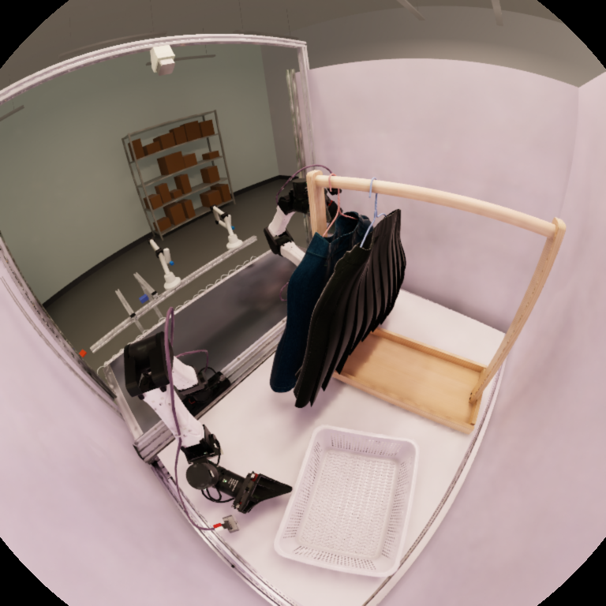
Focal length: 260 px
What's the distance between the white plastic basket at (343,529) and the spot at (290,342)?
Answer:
About 19.2 in.
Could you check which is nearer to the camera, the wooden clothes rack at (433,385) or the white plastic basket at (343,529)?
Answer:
The white plastic basket.
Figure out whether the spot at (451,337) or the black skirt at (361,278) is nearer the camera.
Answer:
The black skirt at (361,278).
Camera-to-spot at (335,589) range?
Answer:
About 13.4 in.
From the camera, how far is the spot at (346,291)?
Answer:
About 20.2 in.
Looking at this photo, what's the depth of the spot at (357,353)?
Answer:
About 34.3 in.
